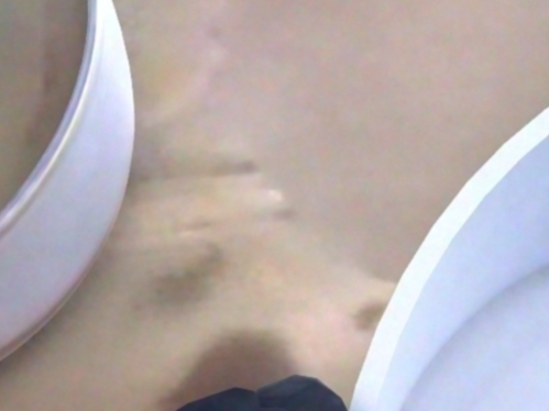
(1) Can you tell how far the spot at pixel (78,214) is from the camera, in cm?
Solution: 22.6 cm
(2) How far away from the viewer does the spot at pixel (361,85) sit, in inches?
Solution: 12.0 in
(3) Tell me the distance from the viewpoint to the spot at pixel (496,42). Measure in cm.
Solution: 30.8 cm
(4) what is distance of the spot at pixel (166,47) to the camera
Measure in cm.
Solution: 31.3 cm
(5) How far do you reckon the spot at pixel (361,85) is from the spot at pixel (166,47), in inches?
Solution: 2.7 in
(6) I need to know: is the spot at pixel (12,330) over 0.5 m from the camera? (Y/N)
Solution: N
